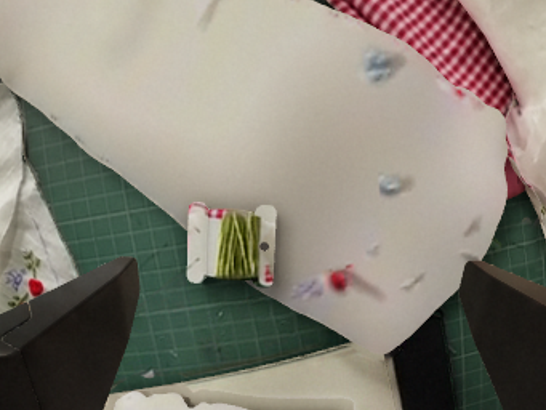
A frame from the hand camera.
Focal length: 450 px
> Point x=311, y=212 farther than point x=463, y=287 by?
about 9.2 cm
> Camera-to-point x=221, y=151 range?
about 20.1 cm
> camera to point x=245, y=282 distance pls
about 20.8 cm
> Could you estimate how far point x=82, y=15 is from the camera?
about 20.0 cm
> How far from point x=311, y=212 is point x=82, y=15?
about 15.0 cm
> How far does point x=471, y=192 lie from the point of view of this shot?
about 19.6 cm
> Give me the depth of point x=168, y=338.
about 21.0 cm
